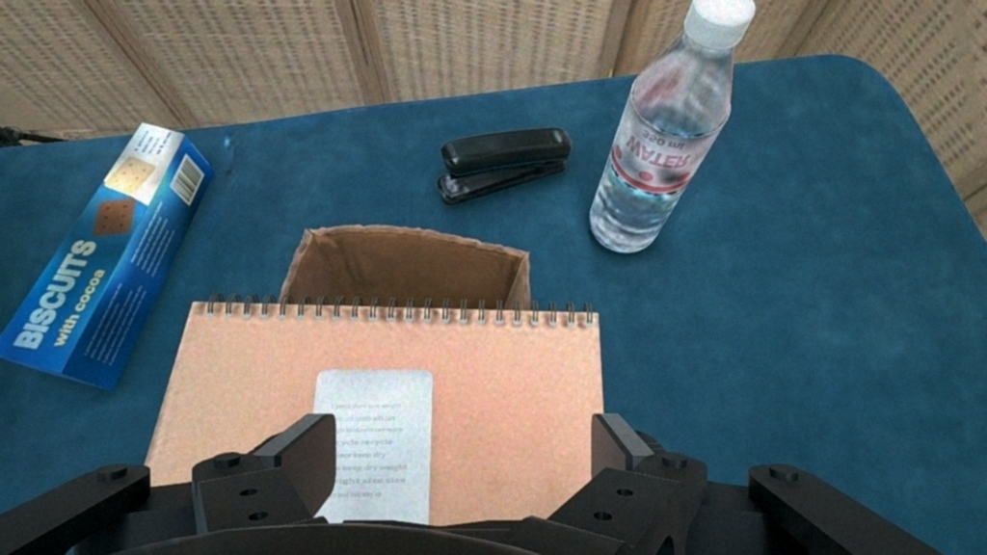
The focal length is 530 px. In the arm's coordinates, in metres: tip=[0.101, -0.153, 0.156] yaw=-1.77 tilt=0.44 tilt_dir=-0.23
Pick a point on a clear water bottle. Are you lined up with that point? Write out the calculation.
Clear water bottle: pixel (686, 76)
Going straight down, the gripper lands at: (472, 475)
Error right in the image ≈ 0.117 m
Error up in the image ≈ 0.205 m
Image right, in the arm's axes = (cos(yaw), sin(yaw)) = (cos(-1.77), sin(-1.77)) = (-0.198, -0.980)
Image up, in the arm's axes = (-sin(yaw), cos(yaw)) = (0.980, -0.198)
Move = error right × image right + error up × image up = 0.117 × (-0.198, -0.980) + 0.205 × (0.980, -0.198) = (0.178, -0.155) m
New position = tip + move = (0.101, -0.153) + (0.178, -0.155) = (0.279, -0.308) m
Length of the move = √(0.178² + (-0.155)²) = 0.236 m
Lined up (within 0.02 m)? 0.236 ≥ 0.02, so no
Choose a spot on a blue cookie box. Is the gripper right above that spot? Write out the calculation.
Blue cookie box: pixel (153, 176)
Going straight down, the gripper lands at: (472, 475)
Error right in the image ≈ -0.265 m
Error up in the image ≈ 0.236 m
Image right, in the arm's axes = (cos(yaw), sin(yaw)) = (cos(-1.77), sin(-1.77)) = (-0.198, -0.980)
Image up, in the arm's axes = (-sin(yaw), cos(yaw)) = (0.980, -0.198)
Move = error right × image right + error up × image up = -0.265 × (-0.198, -0.980) + 0.236 × (0.980, -0.198) = (0.284, 0.213) m
New position = tip + move = (0.101, -0.153) + (0.284, 0.213) = (0.385, 0.060) m
Length of the move = √(0.284² + 0.213²) = 0.355 m
Lined up (within 0.02 m)? 0.355 ≥ 0.02, so no
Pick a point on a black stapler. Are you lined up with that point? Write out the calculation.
Black stapler: pixel (520, 150)
Going straight down, the gripper lands at: (472, 475)
Error right in the image ≈ 0.034 m
Error up in the image ≈ 0.267 m
Image right, in the arm's axes = (cos(yaw), sin(yaw)) = (cos(-1.77), sin(-1.77)) = (-0.198, -0.980)
Image up, in the arm's axes = (-sin(yaw), cos(yaw)) = (0.980, -0.198)
Move = error right × image right + error up × image up = 0.034 × (-0.198, -0.980) + 0.267 × (0.980, -0.198) = (0.255, -0.086) m
New position = tip + move = (0.101, -0.153) + (0.255, -0.086) = (0.356, -0.239) m
Length of the move = √(0.255² + (-0.086)²) = 0.269 m
Lined up (within 0.02 m)? 0.269 ≥ 0.02, so no
